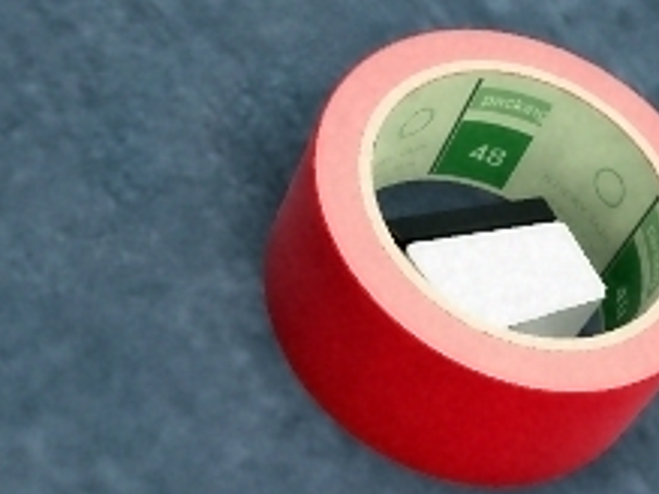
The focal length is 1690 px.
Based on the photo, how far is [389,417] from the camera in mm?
377

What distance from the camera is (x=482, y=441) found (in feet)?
1.23

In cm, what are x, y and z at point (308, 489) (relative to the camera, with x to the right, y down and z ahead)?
(-0.4, 5.4, 37.9)

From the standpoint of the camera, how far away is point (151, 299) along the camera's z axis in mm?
396

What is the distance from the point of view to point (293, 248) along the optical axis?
15.11 inches

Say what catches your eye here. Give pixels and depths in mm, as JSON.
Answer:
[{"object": "red tape roll", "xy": [467, 405], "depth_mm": 363}]

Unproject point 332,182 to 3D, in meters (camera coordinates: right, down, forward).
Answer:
(0.001, -0.014, 0.371)

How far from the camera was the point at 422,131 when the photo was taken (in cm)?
41.7

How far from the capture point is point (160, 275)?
40.0 centimetres

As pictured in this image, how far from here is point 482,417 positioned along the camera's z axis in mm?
366

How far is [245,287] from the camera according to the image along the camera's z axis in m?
0.41
